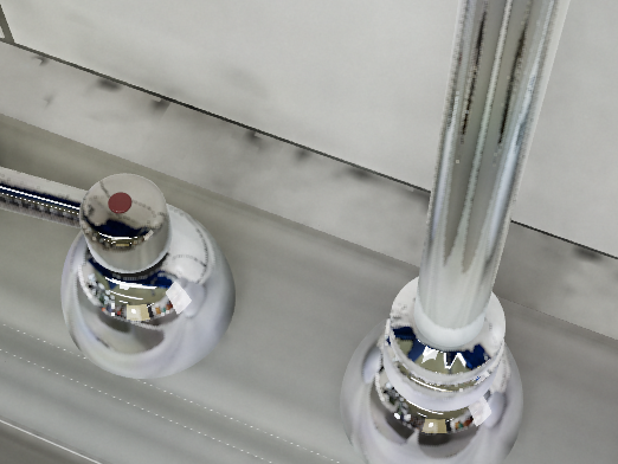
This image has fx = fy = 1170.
<question>How far is the faucet spout at <517, 63> from where the picture was taken?
A) 21.0 centimeters
B) 10.4 centimeters</question>
<answer>A)</answer>
<question>Measure the faucet spout at <517, 63> to the faucet handle at <117, 221>, straight line.
A) 11.3 centimeters
B) 16.5 centimeters
C) 7.8 centimeters
D) 23.9 centimeters</question>
<answer>B)</answer>
<question>I need to know if the spot at <15, 320> is closer than 19 centimeters to the camera.
A) Yes
B) No</question>
<answer>B)</answer>
<question>Need depth of the spot at <146, 452> from the camera.
A) 38.3 centimeters
B) 25.0 centimeters
C) 16.3 centimeters</question>
<answer>A)</answer>
